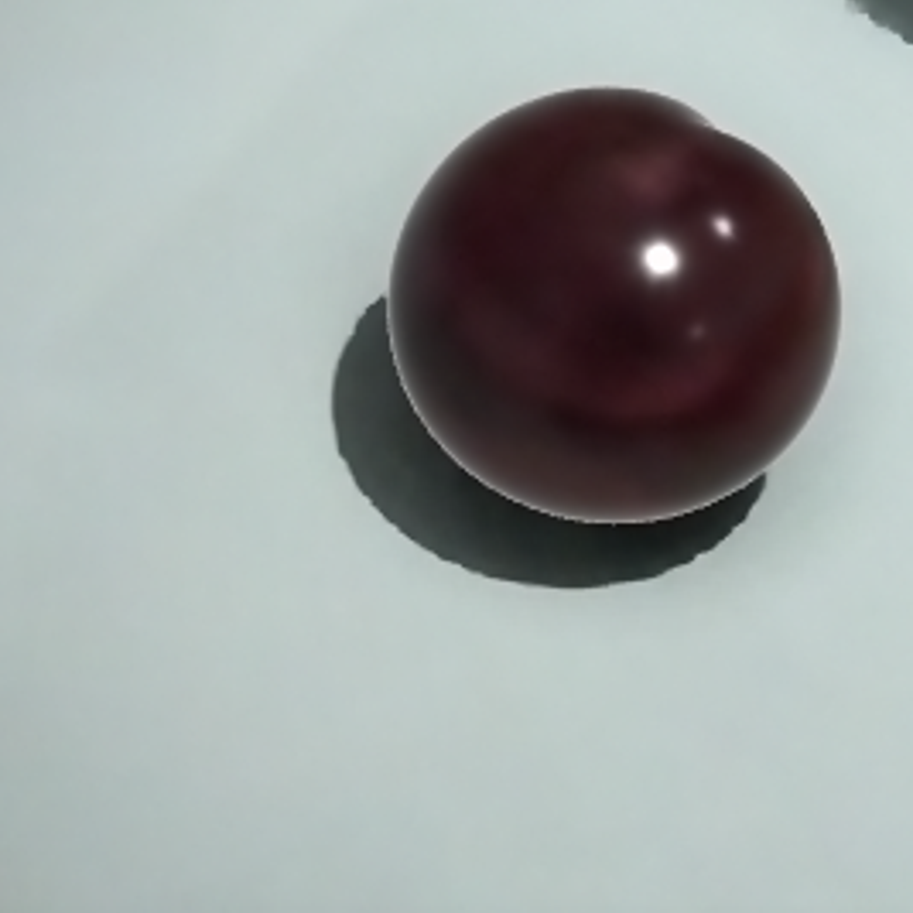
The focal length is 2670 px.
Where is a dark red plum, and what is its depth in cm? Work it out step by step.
Location: (528, 258)
Edge pixels: (419, 191), (802, 428)
Apparent size = sqrt((802 - 419)**2 + (428 - 191)**2) = 450 px
True size ~ 5.3 cm
Distance = focal length * true size / apparent size = 2670 * 5.3 / 450 = 31.4 cm
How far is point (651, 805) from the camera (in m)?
0.300
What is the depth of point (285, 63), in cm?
37.5
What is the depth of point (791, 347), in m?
0.307
